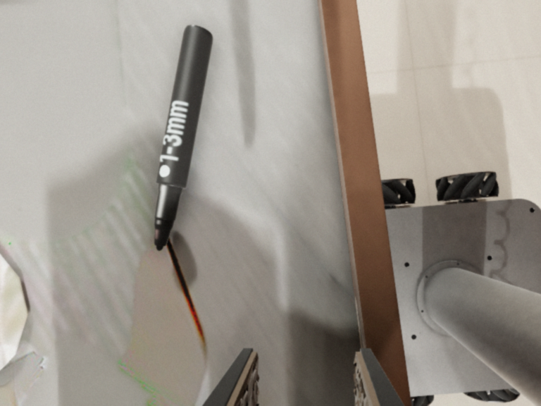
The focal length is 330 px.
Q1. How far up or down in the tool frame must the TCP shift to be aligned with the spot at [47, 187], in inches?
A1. 3.3 in up

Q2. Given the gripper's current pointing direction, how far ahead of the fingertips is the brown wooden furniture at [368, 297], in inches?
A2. Approximately 1.3 in

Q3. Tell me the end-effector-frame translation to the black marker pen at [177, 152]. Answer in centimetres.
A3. 6.9 cm left, 10.0 cm up, 3.8 cm forward

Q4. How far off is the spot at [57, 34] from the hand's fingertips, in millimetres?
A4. Approximately 234 mm

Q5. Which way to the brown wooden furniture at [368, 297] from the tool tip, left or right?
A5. Right

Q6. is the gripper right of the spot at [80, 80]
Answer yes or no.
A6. Yes

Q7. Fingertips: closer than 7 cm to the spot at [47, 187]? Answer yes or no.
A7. No

